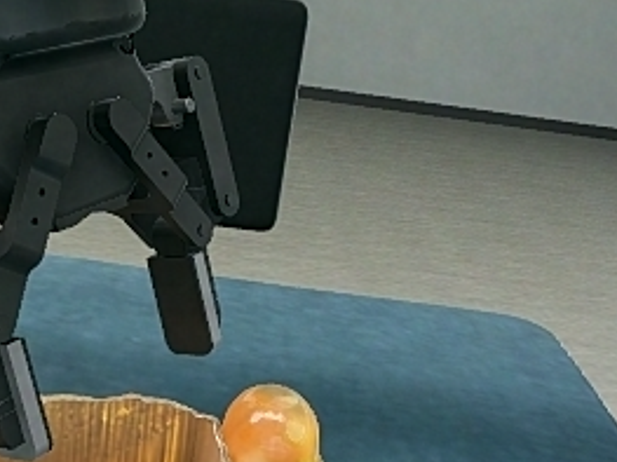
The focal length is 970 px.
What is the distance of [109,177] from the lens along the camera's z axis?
1.011ft

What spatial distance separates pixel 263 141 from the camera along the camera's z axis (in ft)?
5.522

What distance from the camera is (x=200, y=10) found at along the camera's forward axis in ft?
5.256

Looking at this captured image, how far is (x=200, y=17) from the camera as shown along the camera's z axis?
1.606 meters

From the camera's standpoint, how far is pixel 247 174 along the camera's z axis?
5.576 ft

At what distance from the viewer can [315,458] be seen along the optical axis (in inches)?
26.69
